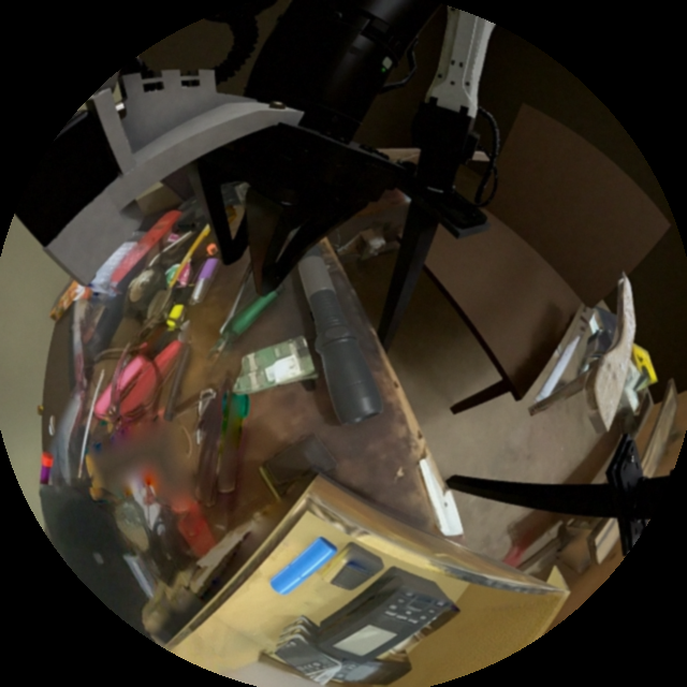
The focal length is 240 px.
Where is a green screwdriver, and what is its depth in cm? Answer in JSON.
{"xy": [242, 316], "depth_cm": 22.3}
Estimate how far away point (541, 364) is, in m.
0.527
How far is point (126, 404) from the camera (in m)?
0.181
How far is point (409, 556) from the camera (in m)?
0.069
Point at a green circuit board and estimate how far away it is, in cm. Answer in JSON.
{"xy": [272, 359], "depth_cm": 21.0}
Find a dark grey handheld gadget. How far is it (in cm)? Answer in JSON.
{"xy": [420, 603], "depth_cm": 9.7}
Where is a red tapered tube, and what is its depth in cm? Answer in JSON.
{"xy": [139, 393], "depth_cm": 18.7}
